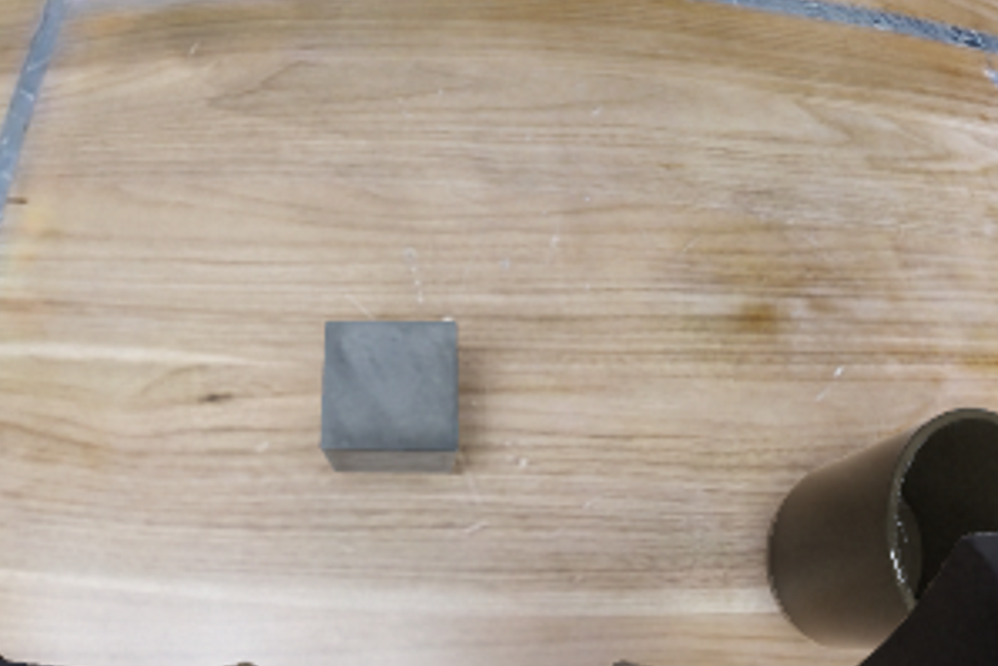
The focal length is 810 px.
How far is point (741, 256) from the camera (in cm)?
37.9
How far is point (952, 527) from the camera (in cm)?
29.9
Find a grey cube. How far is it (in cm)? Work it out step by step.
Position in the image: (383, 386)
Edges: (388, 322), (388, 471)
Size in pixels = 471 − 322 = 149 px
True size ≈ 6.1 cm
Distance from the camera = focal length × true size / size in pixels = 810 × 6.1 / 149 = 33.2 cm
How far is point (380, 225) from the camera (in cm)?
38.2
